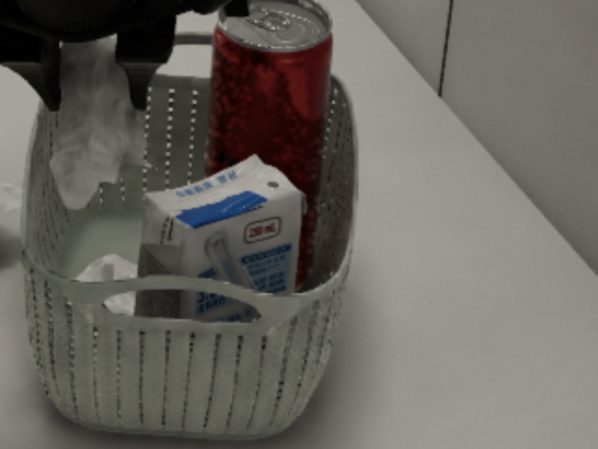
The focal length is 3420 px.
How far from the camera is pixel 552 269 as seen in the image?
5.637 ft

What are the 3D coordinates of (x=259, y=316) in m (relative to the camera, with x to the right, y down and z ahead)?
(-0.018, 0.041, 1.523)

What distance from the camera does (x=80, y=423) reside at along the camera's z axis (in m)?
1.581

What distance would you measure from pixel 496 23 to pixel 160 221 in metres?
0.302

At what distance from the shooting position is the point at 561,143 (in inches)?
68.27

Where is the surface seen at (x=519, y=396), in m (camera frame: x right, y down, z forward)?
(0.105, 0.082, 1.628)

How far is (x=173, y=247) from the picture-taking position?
1.541 metres

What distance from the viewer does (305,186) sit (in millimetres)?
1637

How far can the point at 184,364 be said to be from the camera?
1.541m

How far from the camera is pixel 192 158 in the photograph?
5.629ft

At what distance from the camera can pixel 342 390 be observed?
5.320 feet

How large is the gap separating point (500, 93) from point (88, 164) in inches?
14.00

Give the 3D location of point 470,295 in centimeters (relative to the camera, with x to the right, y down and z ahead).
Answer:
(8.5, 3.5, 169.4)

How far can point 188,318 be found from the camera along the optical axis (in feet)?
5.111
